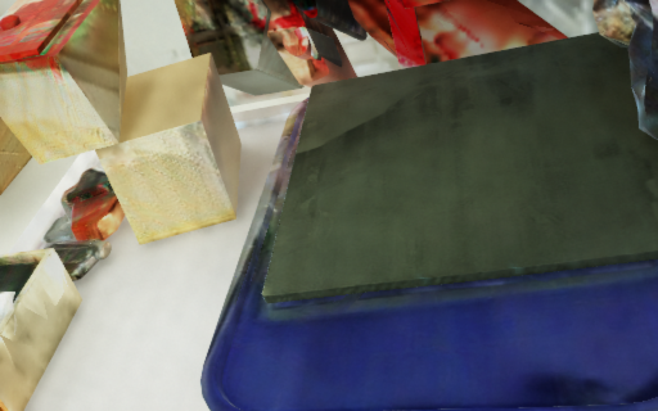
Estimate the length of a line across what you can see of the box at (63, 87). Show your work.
Real size ≈ 11.0 cm
Edges: (63, 25), (63, 157)
Size in pixels = 157 - 25 = 132 px
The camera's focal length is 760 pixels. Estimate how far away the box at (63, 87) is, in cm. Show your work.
Depth = focal length · real size / size in pixels = 760 · 11.0 / 132 = 63.3 cm
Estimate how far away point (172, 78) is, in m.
0.721
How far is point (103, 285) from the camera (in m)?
0.671
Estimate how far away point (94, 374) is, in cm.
58.0
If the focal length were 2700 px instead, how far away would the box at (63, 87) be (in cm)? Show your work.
Depth = focal length · real size / size in pixels = 2700 · 11.0 / 132 = 225.0 cm
